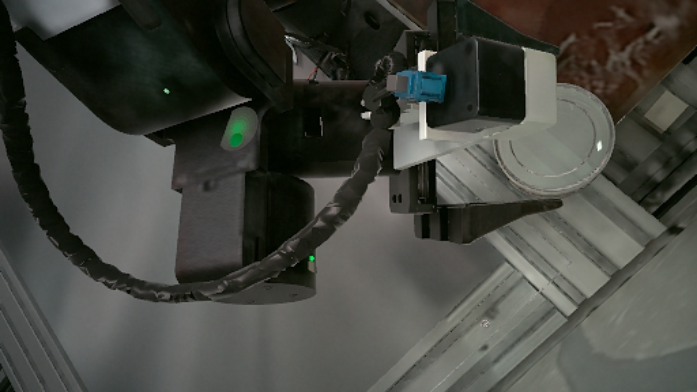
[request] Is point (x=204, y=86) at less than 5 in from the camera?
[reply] no
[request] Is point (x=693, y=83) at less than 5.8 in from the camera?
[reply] no
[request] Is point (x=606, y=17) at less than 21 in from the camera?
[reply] yes
